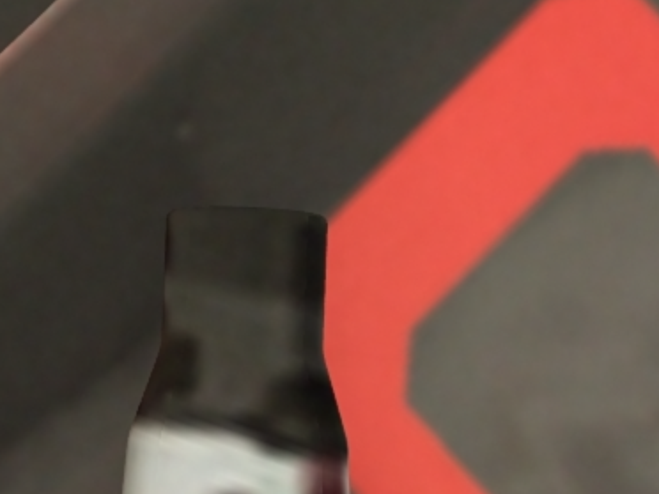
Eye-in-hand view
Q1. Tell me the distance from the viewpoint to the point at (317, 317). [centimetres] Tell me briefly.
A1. The point at (317, 317) is at a depth of 12.1 centimetres.

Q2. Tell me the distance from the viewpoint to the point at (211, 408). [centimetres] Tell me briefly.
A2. The point at (211, 408) is at a depth of 11.6 centimetres.

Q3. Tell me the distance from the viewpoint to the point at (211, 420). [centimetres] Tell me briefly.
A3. The point at (211, 420) is at a depth of 11.6 centimetres.

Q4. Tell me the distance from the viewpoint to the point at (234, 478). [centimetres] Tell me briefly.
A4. The point at (234, 478) is at a depth of 11.5 centimetres.

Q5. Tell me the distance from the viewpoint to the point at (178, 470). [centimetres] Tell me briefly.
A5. The point at (178, 470) is at a depth of 11.6 centimetres.

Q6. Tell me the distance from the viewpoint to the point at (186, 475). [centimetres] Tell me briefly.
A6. The point at (186, 475) is at a depth of 11.6 centimetres.

